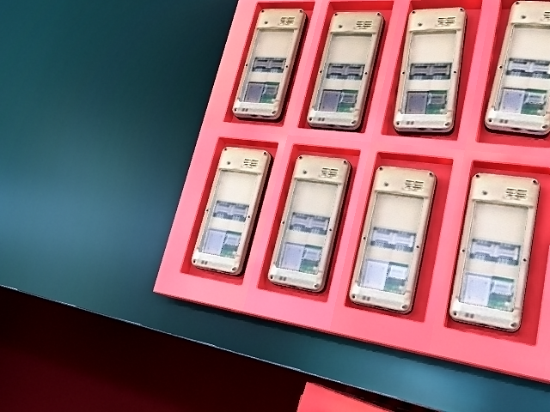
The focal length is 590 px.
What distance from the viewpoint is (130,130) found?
62.6cm

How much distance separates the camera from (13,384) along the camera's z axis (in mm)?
1433

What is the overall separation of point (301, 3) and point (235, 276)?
0.266 m

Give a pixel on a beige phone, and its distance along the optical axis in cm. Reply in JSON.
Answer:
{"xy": [425, 44], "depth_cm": 50.6}

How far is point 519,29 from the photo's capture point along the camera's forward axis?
1.574 feet

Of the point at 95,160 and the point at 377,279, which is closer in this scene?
the point at 377,279

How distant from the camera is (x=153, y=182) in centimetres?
59.4

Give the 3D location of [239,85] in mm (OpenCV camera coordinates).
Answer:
(-33, -113, 558)

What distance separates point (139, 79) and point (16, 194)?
0.187m

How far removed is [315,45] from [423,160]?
0.489ft

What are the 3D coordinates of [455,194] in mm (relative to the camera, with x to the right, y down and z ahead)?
(137, -9, 451)

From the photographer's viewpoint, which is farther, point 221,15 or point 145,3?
point 145,3

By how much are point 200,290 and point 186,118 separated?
19.1cm

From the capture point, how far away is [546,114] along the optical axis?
44.6cm

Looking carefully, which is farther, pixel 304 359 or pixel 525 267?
pixel 304 359

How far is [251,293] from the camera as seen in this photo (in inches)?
19.14

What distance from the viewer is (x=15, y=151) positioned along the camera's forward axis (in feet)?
2.225

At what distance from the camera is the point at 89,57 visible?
0.682 metres
